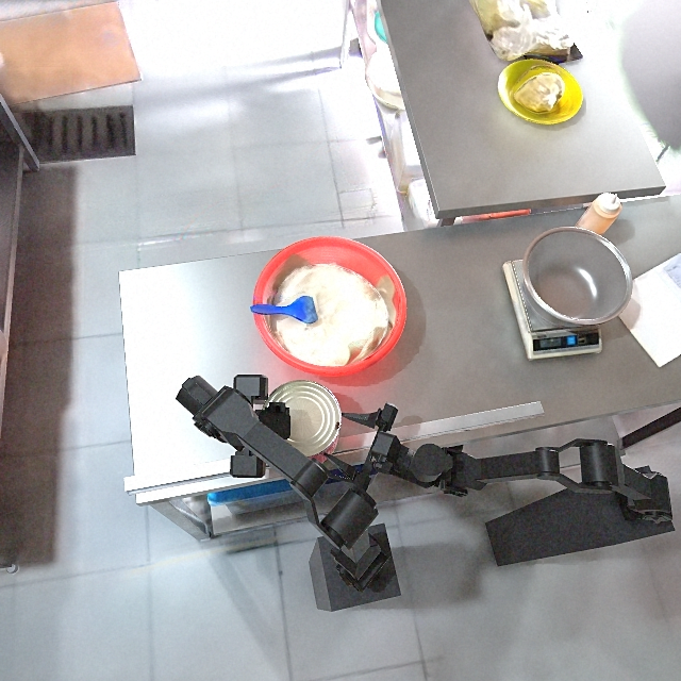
Q: How far away does the steel mixing bowl at (586,272) sit from the point where this was shot?
A: about 1.44 m
Q: How far away does the point at (525,6) sit from the point where this was shot?
A: about 1.66 m
Q: How far away does the metal rail at (510,412) sit from the point where this was shot?
A: about 1.36 m
Q: How far away does the point at (442,339) sit from the point where this was shot?
A: about 1.43 m
